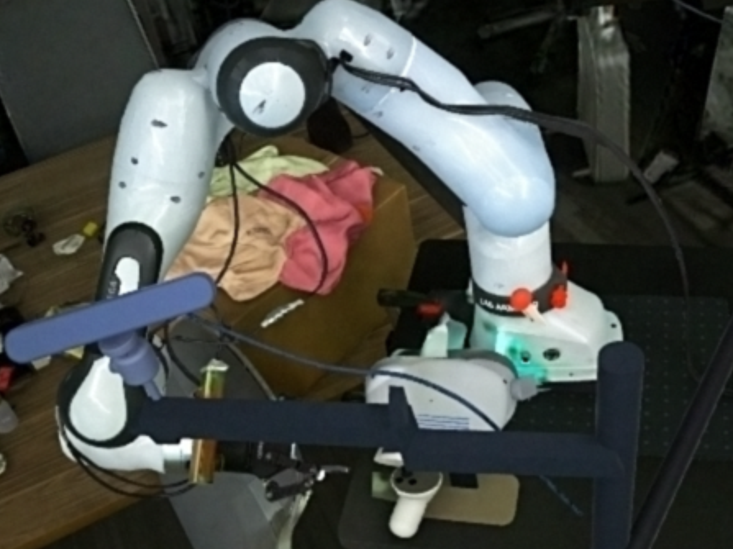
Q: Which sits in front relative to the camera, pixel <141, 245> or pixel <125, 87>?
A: pixel <141, 245>
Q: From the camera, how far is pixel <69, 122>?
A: 287 cm
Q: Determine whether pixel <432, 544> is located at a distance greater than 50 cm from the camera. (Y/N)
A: Y
